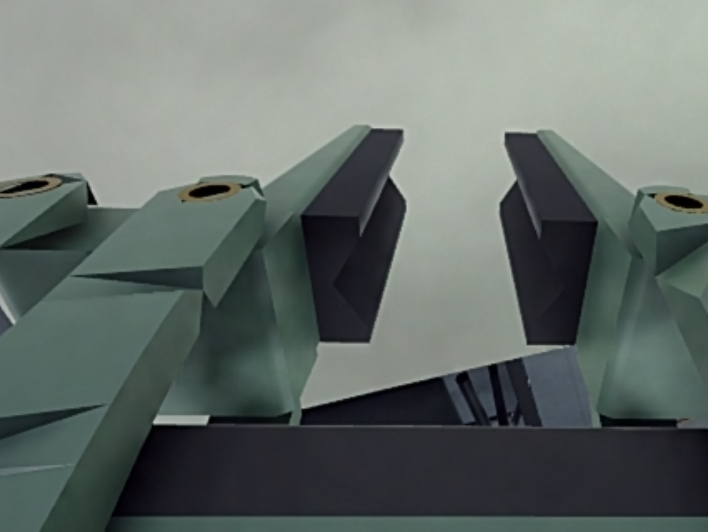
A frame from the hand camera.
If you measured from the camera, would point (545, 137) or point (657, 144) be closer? Point (545, 137)
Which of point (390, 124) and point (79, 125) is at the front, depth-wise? Point (390, 124)
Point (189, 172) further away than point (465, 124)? Yes
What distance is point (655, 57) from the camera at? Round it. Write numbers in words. Thirteen centimetres
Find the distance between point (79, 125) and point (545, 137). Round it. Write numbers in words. Twenty centimetres
